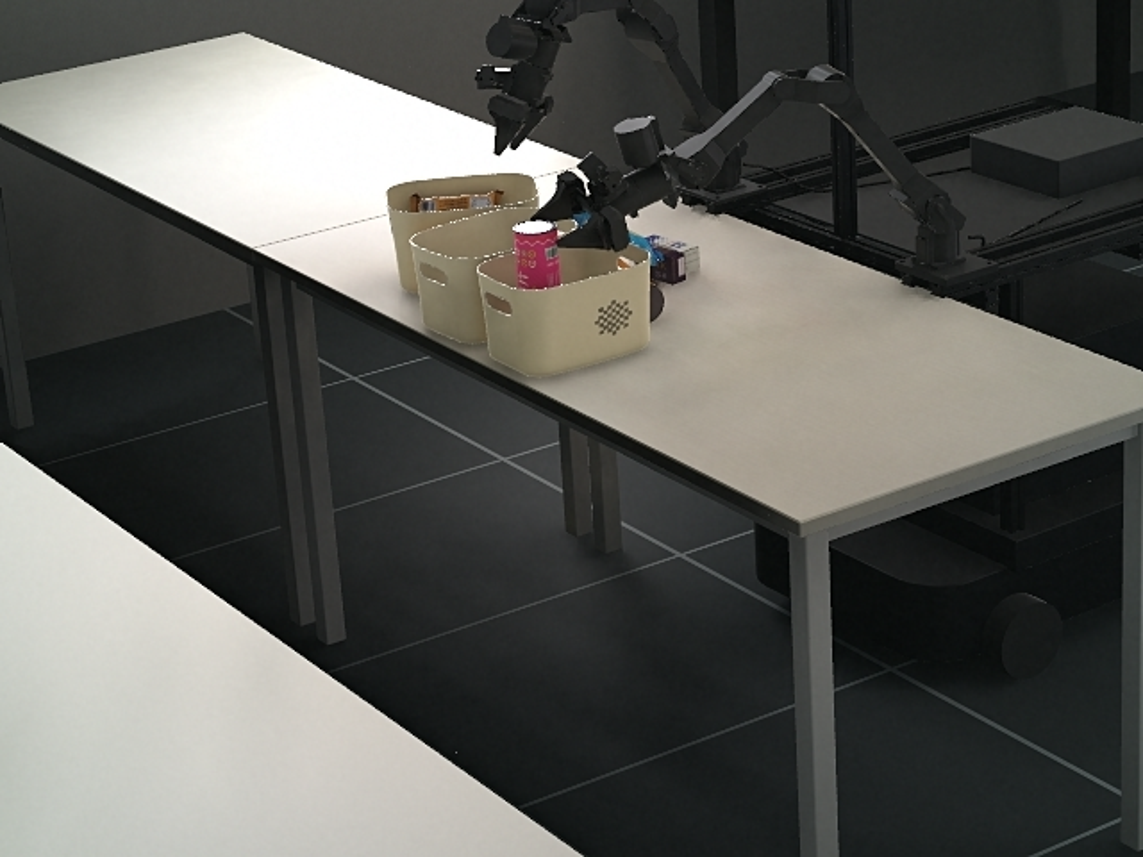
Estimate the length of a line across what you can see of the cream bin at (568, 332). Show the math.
Physical span ≈ 25.2 cm
Edge pixels: (485, 317), (649, 305)
Span in the image = √((649 − 485)² + (317 − 305)²) = 164 px
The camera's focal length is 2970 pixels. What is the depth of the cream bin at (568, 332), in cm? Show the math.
Depth = focal length × physical span ÷ span in the image = 2970 × 25.2 ÷ 164 = 456.4 cm
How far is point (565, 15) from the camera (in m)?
4.772
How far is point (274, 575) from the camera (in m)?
5.692
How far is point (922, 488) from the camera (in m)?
4.030
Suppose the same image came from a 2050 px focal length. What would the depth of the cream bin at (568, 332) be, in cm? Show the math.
Depth = focal length × physical span ÷ span in the image = 2050 × 25.2 ÷ 164 = 315.0 cm
